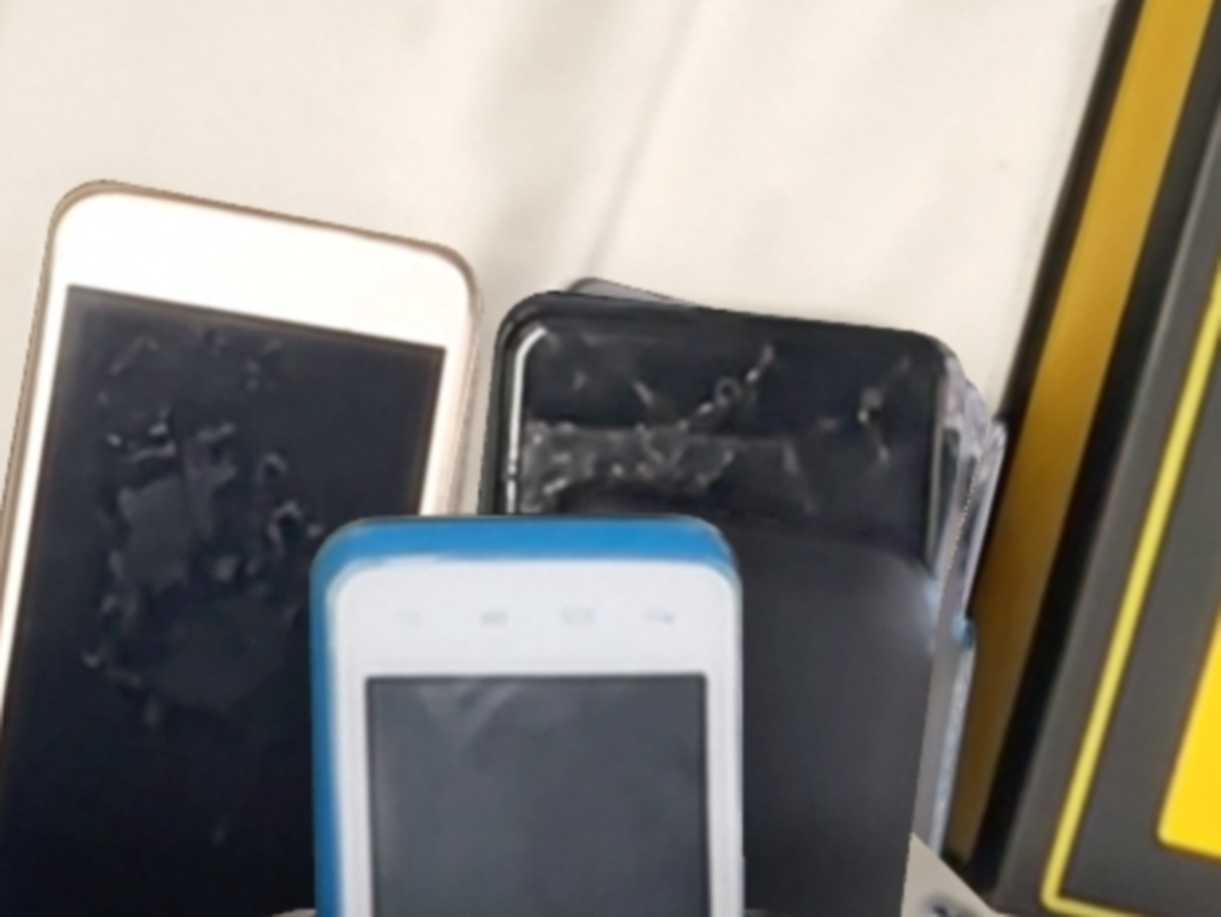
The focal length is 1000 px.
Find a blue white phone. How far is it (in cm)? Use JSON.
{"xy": [455, 905], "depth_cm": 14.2}
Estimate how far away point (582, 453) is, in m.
0.158
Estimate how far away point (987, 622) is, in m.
0.156
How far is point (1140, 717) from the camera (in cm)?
13.3
